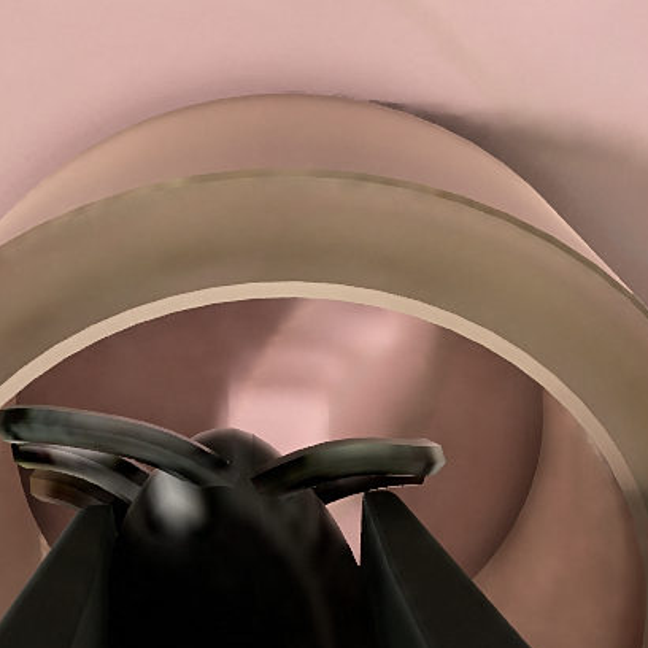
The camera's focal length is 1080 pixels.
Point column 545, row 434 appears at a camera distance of 15.8cm.
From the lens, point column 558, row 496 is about 15.0cm away.
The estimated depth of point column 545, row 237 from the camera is 9.9cm.
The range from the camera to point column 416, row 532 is 9.9cm.
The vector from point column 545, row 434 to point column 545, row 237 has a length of 6.4cm.
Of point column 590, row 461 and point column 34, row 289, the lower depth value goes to point column 34, row 289.
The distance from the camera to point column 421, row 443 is 10.7cm.
